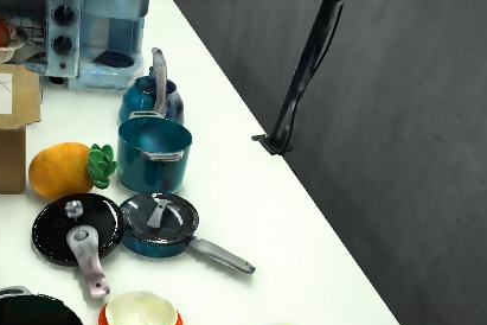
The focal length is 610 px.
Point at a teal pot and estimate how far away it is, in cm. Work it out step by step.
Position in the image: (161, 157)
Endpoints: (116, 150), (189, 156)
Apparent size = √((189 − 116)² + (156 − 150)²) = 73 px
True size ≈ 11.0 cm
Distance = focal length × true size ÷ apparent size = 610 × 11.0 ÷ 73 = 91.9 cm
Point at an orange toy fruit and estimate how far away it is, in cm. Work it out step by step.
Position in the image: (52, 171)
Endpoints: (28, 178), (113, 159)
Apparent size = √((113 − 28)² + (178 − 159)²) = 87 px
True size ≈ 12.7 cm
Distance = focal length × true size ÷ apparent size = 610 × 12.7 ÷ 87 = 89.0 cm
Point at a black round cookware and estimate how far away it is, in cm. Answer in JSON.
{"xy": [68, 243], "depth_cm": 78.5}
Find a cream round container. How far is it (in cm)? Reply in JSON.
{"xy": [132, 317], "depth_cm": 73.1}
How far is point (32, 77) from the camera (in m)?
0.905
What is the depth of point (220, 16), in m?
1.999
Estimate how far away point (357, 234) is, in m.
1.325
